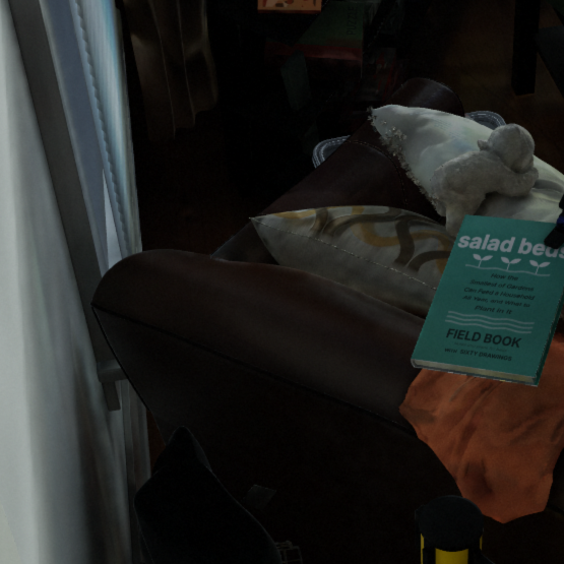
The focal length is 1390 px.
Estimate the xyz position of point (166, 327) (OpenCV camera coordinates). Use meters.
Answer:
(-0.168, 0.066, 2.019)

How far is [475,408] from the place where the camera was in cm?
176.0

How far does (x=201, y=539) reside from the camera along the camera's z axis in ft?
5.542

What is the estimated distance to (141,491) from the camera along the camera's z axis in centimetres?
175.2

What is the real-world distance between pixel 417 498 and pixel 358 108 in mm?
1714

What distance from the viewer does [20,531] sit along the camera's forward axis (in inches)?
52.99

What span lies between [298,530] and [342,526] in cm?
13.5

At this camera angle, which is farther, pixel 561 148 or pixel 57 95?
pixel 561 148

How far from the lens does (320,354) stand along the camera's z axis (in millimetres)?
1886

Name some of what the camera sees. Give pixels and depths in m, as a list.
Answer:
- white plush bear (464, 194): 2.032 m
- teal book (491, 289): 1.764 m
- black backpack (228, 547): 1.678 m

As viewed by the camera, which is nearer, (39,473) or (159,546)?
(39,473)

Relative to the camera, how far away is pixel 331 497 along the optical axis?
84.66 inches

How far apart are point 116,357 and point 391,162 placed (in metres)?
0.628

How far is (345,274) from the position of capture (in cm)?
214.2

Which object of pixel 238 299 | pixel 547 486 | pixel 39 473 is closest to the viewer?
pixel 39 473

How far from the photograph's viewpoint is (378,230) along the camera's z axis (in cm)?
213.4

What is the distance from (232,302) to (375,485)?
339mm

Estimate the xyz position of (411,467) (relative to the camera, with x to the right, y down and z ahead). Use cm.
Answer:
(17.6, 25.4, 189.9)
